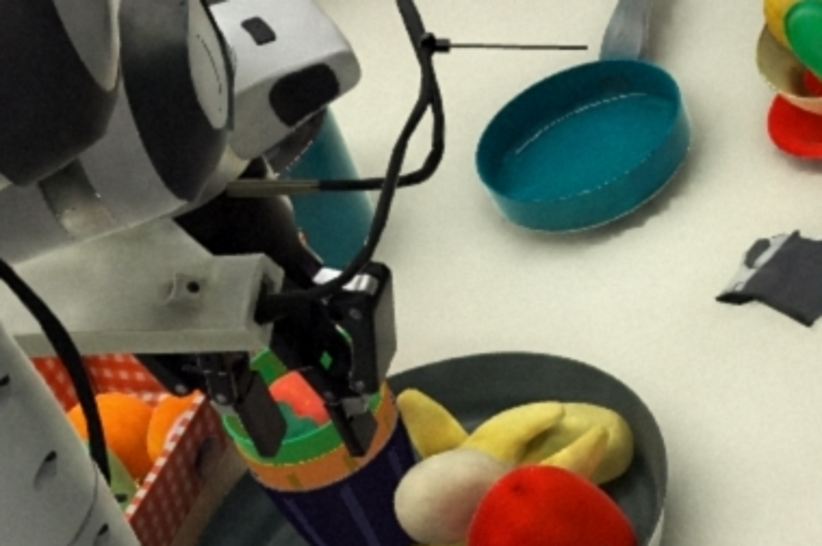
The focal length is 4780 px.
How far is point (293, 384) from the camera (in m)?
2.273
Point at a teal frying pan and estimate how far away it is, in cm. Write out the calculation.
Position in the image: (525, 159)
Opposite edges: (505, 218), (665, 71)
Apparent size = √((665 − 505)² + (218 − 71)²) = 217 px
True size ≈ 11.9 cm
Distance from the camera = focal length × true size ÷ apparent size = 4780 × 11.9 ÷ 217 = 262.1 cm
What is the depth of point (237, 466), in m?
2.377
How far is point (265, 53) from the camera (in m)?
1.991
